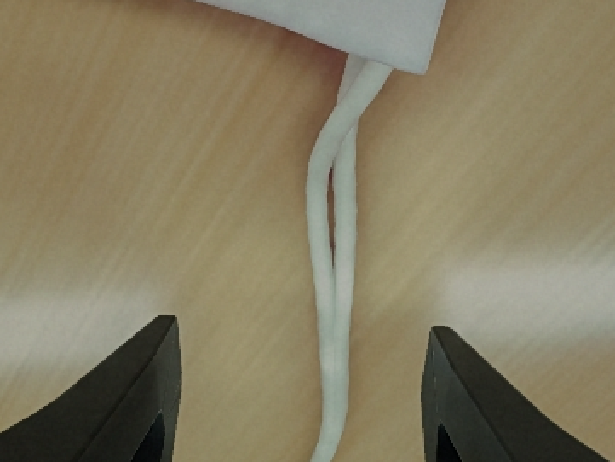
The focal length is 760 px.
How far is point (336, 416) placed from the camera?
14.3 cm

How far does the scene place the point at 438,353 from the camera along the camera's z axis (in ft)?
0.35

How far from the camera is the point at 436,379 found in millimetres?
106

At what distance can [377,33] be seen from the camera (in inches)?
3.58

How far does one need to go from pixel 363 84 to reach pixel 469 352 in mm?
38

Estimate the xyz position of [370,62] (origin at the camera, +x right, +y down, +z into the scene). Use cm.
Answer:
(0.8, -2.1, 9.5)

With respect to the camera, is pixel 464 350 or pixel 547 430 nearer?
pixel 547 430

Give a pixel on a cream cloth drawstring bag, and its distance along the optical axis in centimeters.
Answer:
(367, 5), 9.0 centimeters

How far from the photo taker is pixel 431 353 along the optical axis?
0.365ft

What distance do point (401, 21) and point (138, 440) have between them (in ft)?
0.20

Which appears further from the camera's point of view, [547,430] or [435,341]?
[435,341]

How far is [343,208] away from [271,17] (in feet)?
0.11

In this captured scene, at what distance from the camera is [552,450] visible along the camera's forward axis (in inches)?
2.92

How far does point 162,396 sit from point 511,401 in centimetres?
4.6

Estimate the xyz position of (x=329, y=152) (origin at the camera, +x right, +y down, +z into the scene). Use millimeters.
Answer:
(3, -11, 109)

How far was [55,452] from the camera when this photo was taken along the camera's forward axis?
0.07m

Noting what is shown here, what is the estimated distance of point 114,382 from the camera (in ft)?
0.28
